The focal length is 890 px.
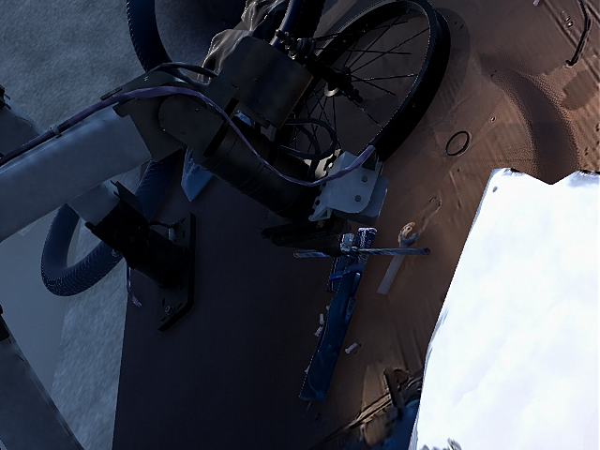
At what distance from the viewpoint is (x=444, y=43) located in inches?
41.61

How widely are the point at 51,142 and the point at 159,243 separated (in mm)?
497

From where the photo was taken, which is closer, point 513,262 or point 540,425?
point 540,425

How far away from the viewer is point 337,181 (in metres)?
0.788

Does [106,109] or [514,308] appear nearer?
[514,308]

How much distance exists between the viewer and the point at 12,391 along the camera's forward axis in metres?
0.782

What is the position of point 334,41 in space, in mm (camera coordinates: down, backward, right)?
(-256, -1238, 48)

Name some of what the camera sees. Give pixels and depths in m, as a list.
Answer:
- dark blue tire [99, 257]: 1.454 m
- thin metal bar [352, 251]: 0.943 m

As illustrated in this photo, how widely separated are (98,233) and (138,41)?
18.03 inches

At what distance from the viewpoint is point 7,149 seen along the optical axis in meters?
1.108

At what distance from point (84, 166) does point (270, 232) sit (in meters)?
0.209

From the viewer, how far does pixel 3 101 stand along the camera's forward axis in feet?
3.529

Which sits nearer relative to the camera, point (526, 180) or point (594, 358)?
point (594, 358)

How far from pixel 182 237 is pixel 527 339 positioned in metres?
0.771

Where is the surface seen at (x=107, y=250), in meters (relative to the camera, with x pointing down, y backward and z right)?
(0.042, -1.448, -0.315)

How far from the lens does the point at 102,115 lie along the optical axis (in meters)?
0.744

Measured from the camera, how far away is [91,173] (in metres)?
0.752

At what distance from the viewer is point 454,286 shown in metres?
0.772
